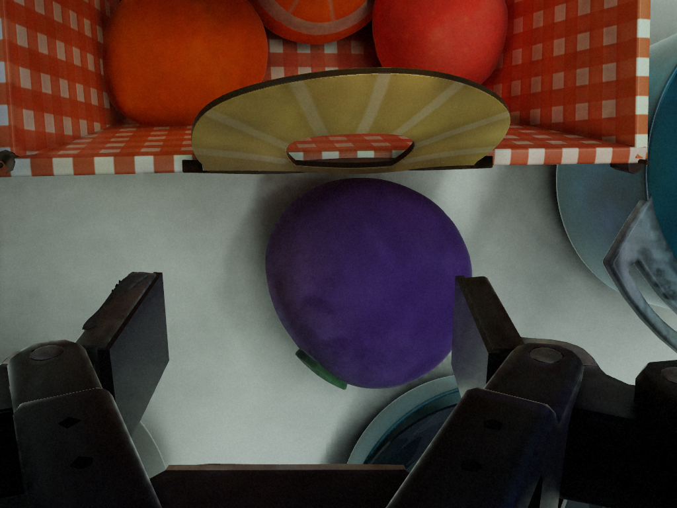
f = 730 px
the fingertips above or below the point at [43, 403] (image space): above
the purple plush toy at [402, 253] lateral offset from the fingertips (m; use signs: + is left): -0.03
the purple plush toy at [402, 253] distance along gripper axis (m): 0.07
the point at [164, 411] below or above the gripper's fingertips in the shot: below
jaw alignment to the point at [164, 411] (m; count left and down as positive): 0.06, 0.09
